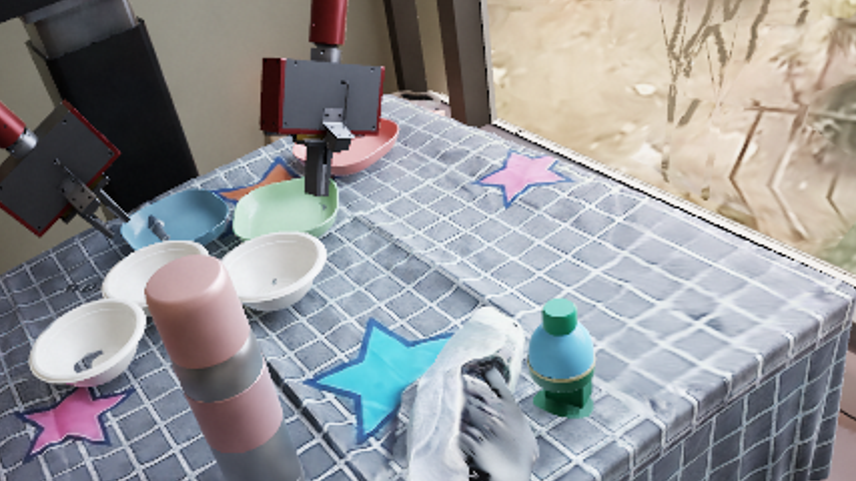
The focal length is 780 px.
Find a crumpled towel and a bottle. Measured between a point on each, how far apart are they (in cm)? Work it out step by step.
Crumpled towel: at (466, 425), depth ≈ 66.7 cm
Bottle: at (273, 471), depth ≈ 65.8 cm
Offset across the image ≈ 16.9 cm
Depth offset = 66.7 − 65.8 = 0.9 cm
Straight-line distance = √(offset across the image² + depth offset²) = √(16.9² + 0.9²) = 16.9 cm
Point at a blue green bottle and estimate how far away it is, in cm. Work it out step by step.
Pixel: (564, 379)
Edges: (529, 370), (595, 370)
Size in pixels = 595 − 529 = 66 px
Real size ≈ 5.4 cm
Depth = focal length × real size / size in pixels = 780 × 5.4 / 66 = 63.8 cm
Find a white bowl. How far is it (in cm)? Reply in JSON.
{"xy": [297, 271], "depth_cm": 95.9}
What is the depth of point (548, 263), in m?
0.874
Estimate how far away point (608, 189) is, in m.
0.935
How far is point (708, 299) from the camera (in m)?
0.763
